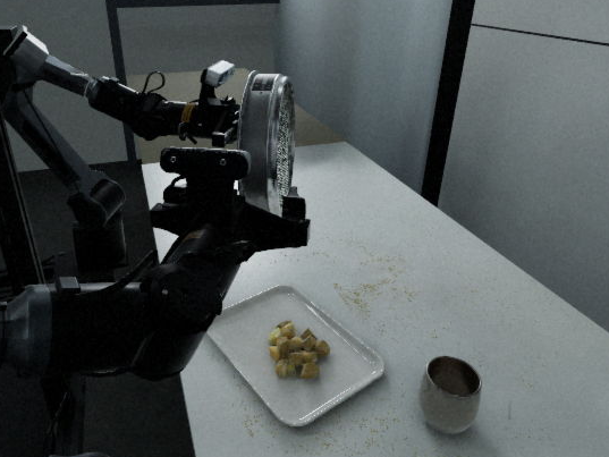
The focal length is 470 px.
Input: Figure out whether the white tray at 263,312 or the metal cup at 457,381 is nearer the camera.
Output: the metal cup
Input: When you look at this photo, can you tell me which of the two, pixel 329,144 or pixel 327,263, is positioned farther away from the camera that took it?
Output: pixel 329,144
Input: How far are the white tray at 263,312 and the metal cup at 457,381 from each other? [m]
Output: roughly 0.32 meters
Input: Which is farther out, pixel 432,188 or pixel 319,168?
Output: pixel 432,188
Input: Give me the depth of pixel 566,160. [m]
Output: roughly 1.34 meters
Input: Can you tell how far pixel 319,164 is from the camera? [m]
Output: roughly 1.44 meters
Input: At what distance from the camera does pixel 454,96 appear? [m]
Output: roughly 1.69 meters
